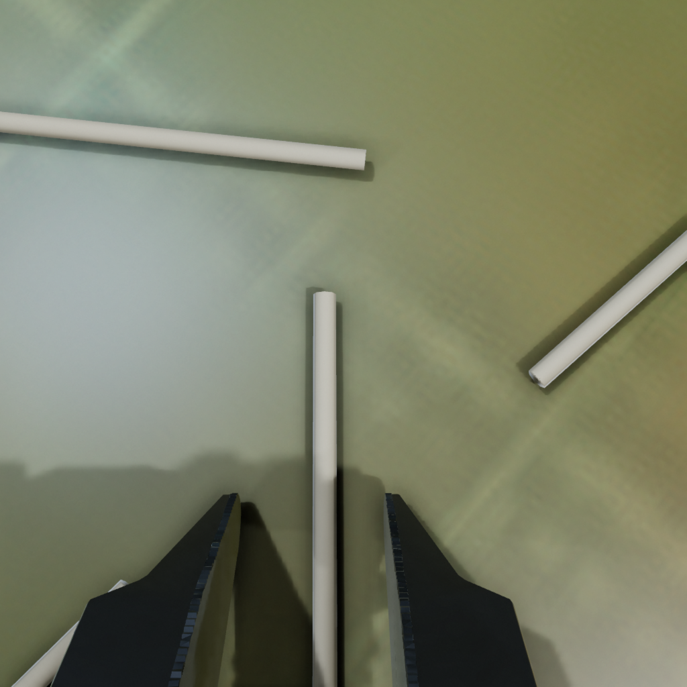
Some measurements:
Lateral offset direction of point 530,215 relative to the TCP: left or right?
Right
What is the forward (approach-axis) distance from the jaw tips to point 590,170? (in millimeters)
33mm
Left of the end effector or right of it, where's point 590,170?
Right
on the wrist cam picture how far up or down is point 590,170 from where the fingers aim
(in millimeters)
48mm up
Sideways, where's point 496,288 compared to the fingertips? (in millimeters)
31mm right
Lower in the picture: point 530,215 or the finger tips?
The finger tips
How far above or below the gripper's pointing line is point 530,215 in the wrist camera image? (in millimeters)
41mm up
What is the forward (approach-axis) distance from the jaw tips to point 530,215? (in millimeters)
29mm
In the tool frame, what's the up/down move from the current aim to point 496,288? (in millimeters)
30mm up
